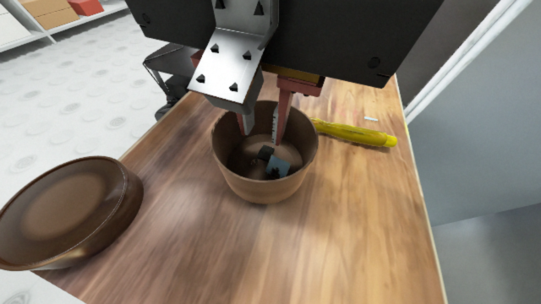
Estimate the distance from the camera to the yellow handled screwdriver at (365, 134). Tell me briefly. 0.207 metres.
Any idea how far the spot at (205, 188) is from the yellow handled screwdriver at (365, 134)? Tell me briefly. Just about 0.206 metres.
Give an estimate of the distance between the spot at (250, 219) and the spot at (88, 77). Tell me briefly. approx 1.625 metres
